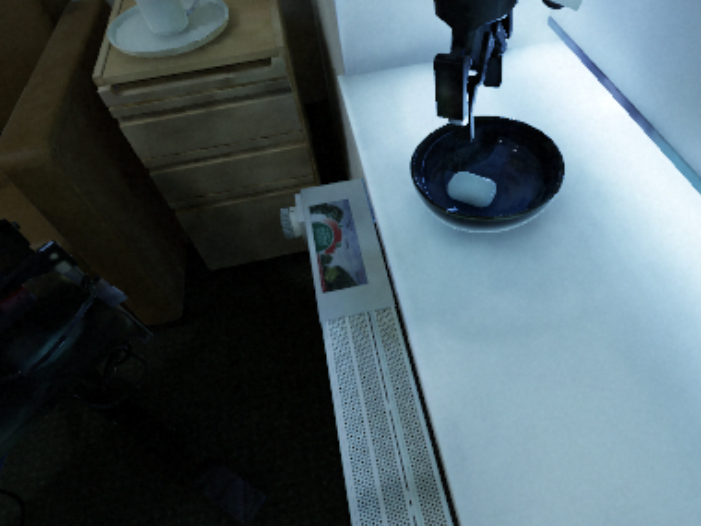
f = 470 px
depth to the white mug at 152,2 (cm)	99.4
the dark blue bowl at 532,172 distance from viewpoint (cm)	59.3
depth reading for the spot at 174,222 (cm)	152.7
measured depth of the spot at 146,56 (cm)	102.0
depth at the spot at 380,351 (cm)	68.2
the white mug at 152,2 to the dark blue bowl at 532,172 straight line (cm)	85.7
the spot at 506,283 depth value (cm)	52.9
